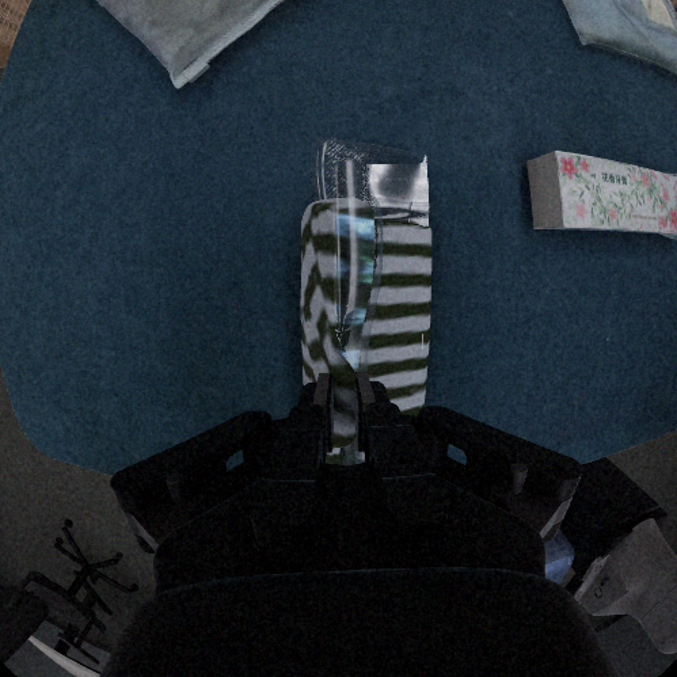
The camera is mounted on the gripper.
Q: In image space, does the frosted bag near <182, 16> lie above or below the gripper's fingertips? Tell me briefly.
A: The frosted bag near <182, 16> appears above the gripper's fingertips in the image.
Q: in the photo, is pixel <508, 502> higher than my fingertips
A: No.
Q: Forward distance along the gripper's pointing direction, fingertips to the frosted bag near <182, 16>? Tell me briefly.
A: Around 7.4 cm forward.
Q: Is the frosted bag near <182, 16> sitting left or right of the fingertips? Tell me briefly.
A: Left for the frosted bag near <182, 16>.
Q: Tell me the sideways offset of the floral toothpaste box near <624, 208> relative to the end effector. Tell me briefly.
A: Should be 23.4 cm to the right.
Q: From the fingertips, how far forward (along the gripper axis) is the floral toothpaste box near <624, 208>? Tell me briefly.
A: Approx. 6.3 cm.
